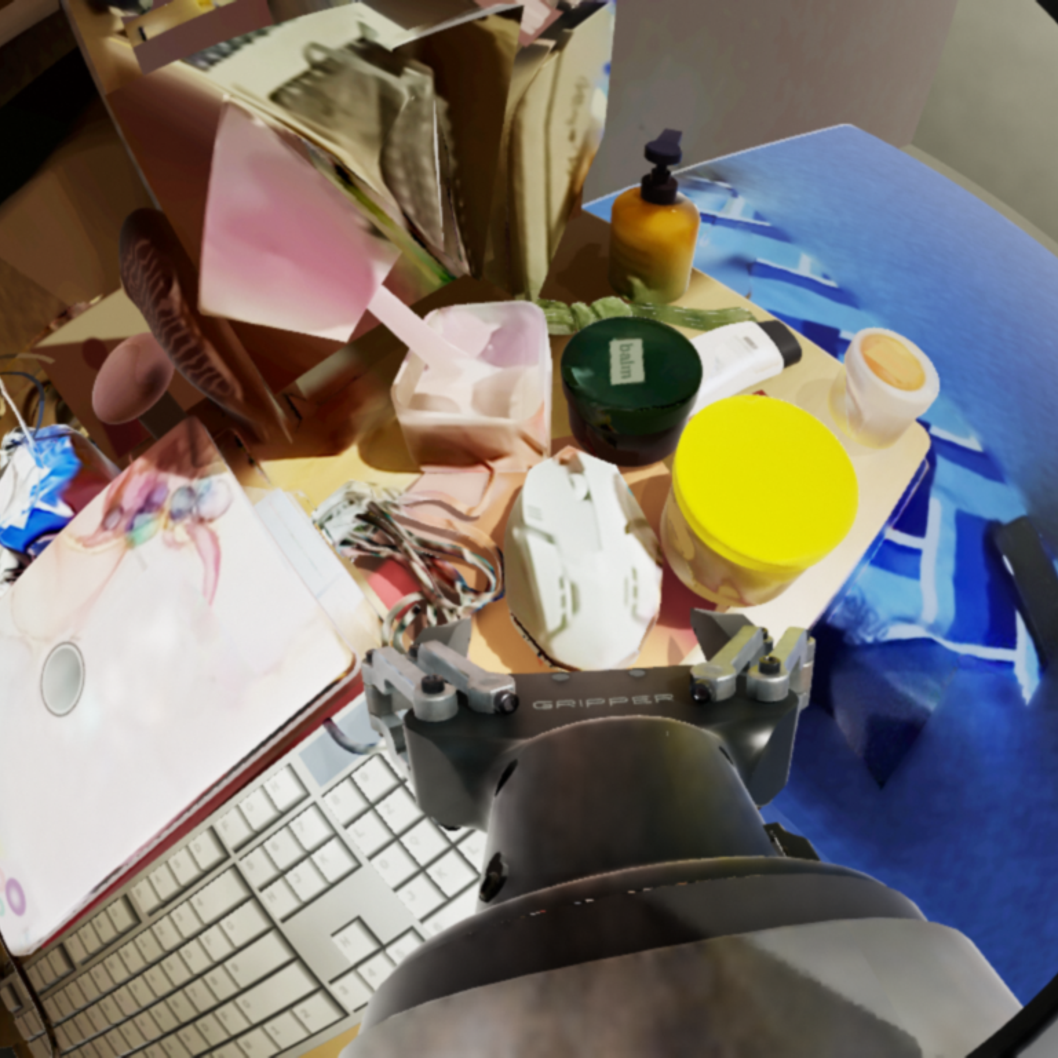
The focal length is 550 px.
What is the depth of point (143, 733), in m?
0.216
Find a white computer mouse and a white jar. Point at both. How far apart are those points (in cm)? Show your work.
White computer mouse: pixel (593, 524), depth: about 26.6 cm
White jar: pixel (852, 413), depth: about 32.3 cm
Difference across the image: about 19.7 cm
Depth difference = 32.3 - 26.6 = 5.7 cm
Total distance = sqrt(difference across the image^2 + depth difference^2) = sqrt(19.7^2 + 5.7^2) = 20.5 cm
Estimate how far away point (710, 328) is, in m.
0.380
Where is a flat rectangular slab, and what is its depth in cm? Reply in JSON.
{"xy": [189, 693], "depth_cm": 22.7}
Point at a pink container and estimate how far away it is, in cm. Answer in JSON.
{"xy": [495, 389], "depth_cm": 31.8}
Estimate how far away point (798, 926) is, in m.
0.029
